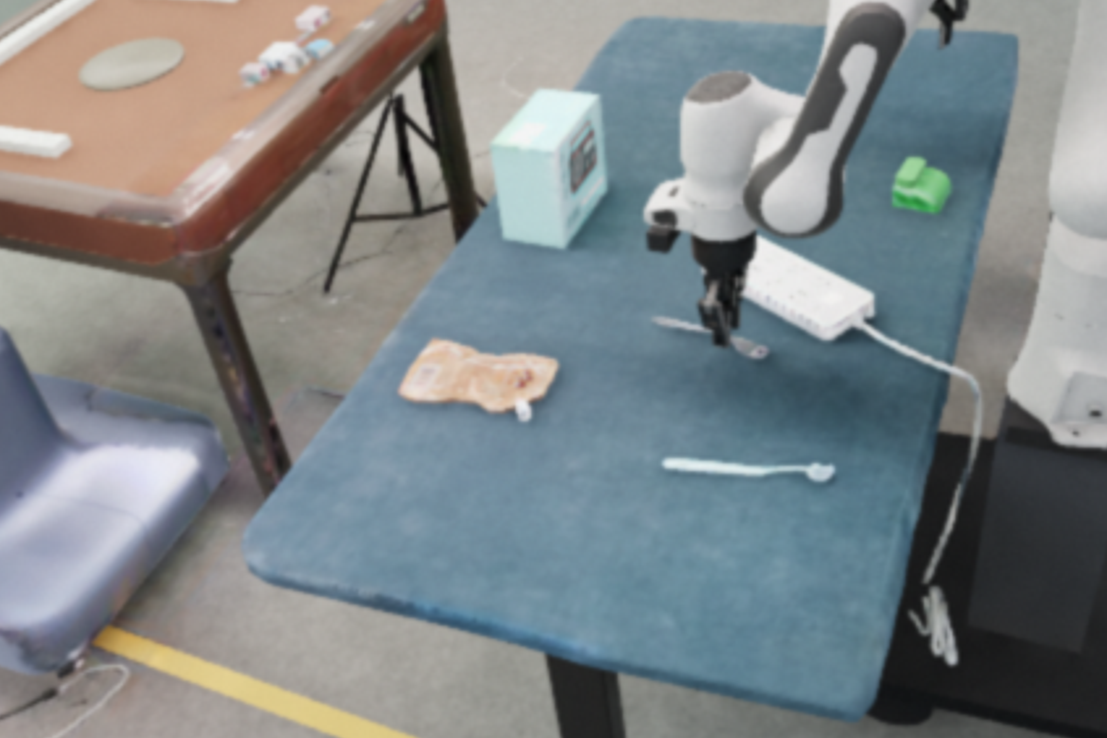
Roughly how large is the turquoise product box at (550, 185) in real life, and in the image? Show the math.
Physical span ≈ 24.4 cm
Endpoints: (542, 89), (555, 245)
Span in pixels = √((555 - 542)² + (245 - 89)²) = 157 px
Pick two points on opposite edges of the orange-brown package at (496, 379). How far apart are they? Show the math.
Physical span ≈ 18.6 cm
Endpoints: (411, 368), (546, 387)
Span in pixels = √((546 - 411)² + (387 - 368)²) = 136 px
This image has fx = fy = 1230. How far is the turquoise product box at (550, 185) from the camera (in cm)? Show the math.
Depth = focal length × physical span / span in pixels = 1230 × 24.4 / 157 = 191.2 cm
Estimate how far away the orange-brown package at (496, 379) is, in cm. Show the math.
Depth = focal length × physical span / span in pixels = 1230 × 18.6 / 136 = 168.2 cm
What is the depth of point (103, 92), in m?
2.453
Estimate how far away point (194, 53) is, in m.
2.532
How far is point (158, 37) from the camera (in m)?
2.624
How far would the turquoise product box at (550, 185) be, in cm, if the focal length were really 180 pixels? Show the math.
Depth = focal length × physical span / span in pixels = 180 × 24.4 / 157 = 28.0 cm
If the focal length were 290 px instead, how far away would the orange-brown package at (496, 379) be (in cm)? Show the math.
Depth = focal length × physical span / span in pixels = 290 × 18.6 / 136 = 39.7 cm
